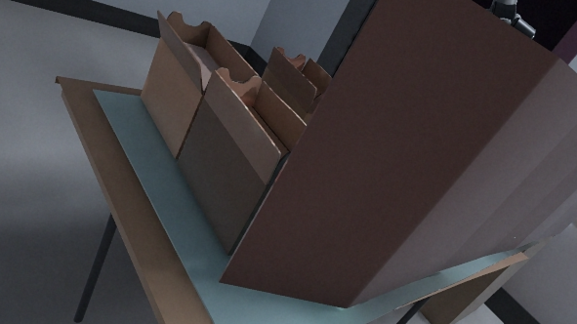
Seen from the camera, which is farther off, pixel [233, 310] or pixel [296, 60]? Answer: pixel [296, 60]
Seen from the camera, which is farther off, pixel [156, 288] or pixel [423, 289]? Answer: pixel [423, 289]
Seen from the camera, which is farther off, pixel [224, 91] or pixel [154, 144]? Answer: pixel [154, 144]
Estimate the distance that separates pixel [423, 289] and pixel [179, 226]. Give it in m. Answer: 0.471
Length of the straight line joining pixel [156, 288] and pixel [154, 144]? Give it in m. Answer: 0.314
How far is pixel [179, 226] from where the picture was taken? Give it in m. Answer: 0.586
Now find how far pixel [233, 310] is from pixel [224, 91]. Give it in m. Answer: 0.309
